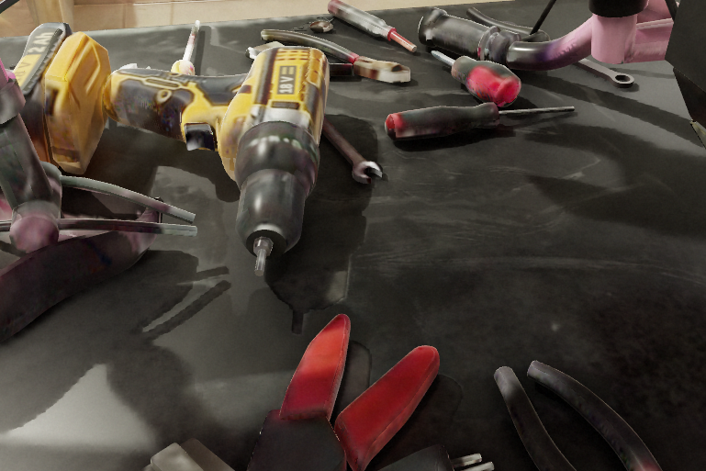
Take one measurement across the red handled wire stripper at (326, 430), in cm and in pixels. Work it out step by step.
True size ≈ 4.9 cm
Edges: (282, 404), (372, 458)
Size in the image = √((372 − 282)² + (458 − 404)²) = 105 px
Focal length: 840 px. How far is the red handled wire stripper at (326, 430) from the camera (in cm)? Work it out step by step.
Distance from the camera = focal length × true size / size in the image = 840 × 4.9 / 105 = 39.2 cm
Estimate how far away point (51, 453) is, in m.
0.411
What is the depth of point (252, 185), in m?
0.501
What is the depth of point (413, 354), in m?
0.425
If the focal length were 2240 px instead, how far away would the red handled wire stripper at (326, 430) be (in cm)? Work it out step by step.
Distance from the camera = focal length × true size / size in the image = 2240 × 4.9 / 105 = 104.5 cm
